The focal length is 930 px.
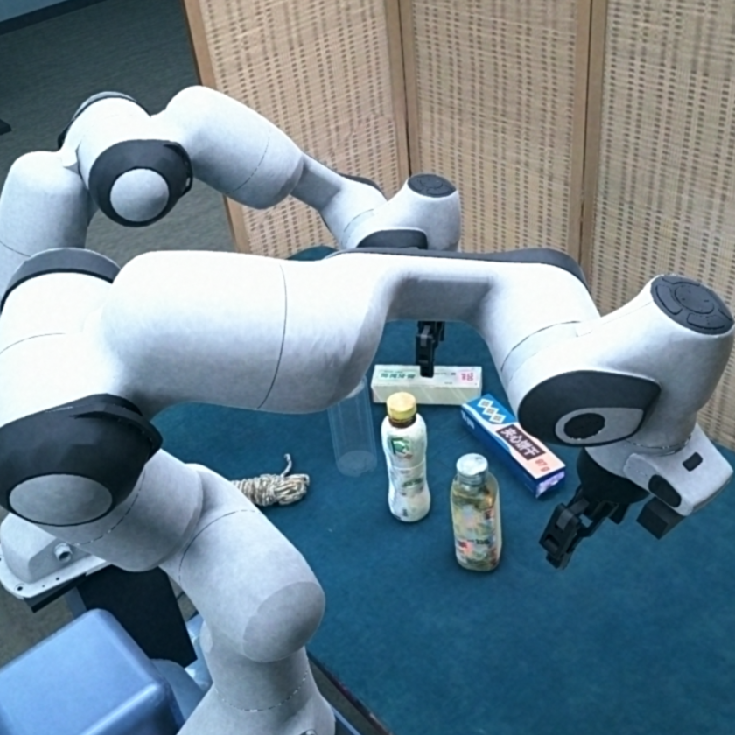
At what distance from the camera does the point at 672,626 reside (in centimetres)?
122.4

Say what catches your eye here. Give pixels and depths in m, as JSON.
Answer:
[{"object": "white bottle", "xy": [410, 443], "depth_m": 1.305}]

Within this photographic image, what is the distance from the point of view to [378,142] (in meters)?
2.16

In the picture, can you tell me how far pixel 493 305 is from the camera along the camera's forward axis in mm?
795

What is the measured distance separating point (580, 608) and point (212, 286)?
84.4 centimetres

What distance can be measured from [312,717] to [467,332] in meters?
0.90

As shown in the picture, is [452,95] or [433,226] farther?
[452,95]

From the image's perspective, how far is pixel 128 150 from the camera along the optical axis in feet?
3.45

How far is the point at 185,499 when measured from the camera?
0.82 m

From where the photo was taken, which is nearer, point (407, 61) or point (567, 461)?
point (567, 461)

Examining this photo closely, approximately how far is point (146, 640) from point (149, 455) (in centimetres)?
101.2

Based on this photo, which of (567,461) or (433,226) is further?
(567,461)

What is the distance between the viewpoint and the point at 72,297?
0.67 meters

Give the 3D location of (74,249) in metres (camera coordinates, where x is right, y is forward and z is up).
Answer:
(-0.222, 0.704, 0.089)

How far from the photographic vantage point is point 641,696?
114.8 cm

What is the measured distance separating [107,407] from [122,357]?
0.04 metres

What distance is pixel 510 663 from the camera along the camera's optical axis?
1202mm

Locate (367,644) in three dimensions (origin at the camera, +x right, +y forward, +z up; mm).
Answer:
(0, 1246, -372)
